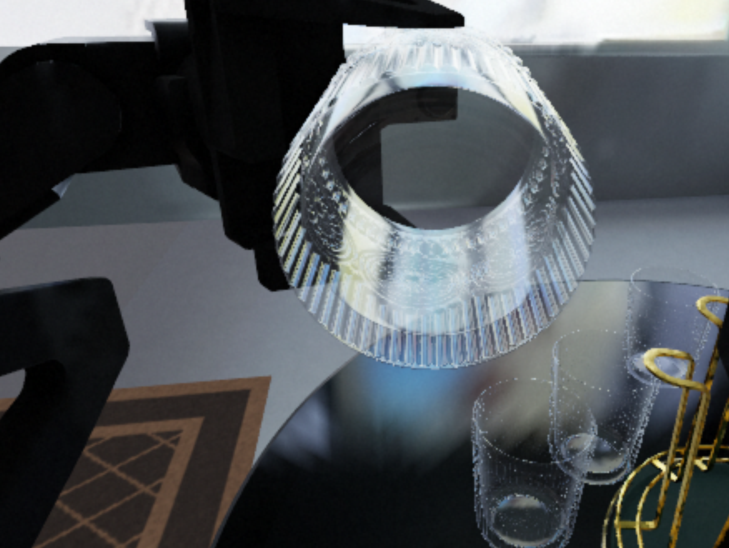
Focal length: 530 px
Question: How much is the distance from the gold cup stand at pixel column 716, row 497 to the clear glass at pixel column 438, row 179 (cm)? Digits only.
Answer: 41.0

Question: Not the length, the width: how wide is the clear glass at pixel column 438, row 179 (cm)? Digits only.
Answer: 6.4

Question: ok so the gold cup stand at pixel column 716, row 497 and the clear glass at pixel column 438, row 179, which one is further away from the camera in this shot
Answer: gold cup stand

